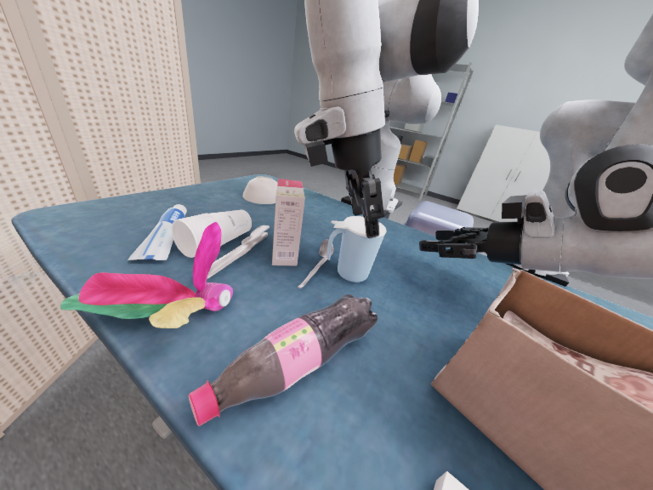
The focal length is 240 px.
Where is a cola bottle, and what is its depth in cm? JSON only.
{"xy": [279, 353], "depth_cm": 24.4}
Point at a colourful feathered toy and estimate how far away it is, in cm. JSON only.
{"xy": [121, 299], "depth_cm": 25.3}
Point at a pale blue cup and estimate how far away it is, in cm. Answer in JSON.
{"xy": [355, 264], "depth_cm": 44.3}
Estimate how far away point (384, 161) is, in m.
0.751
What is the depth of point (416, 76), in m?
0.625
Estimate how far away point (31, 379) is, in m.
0.788
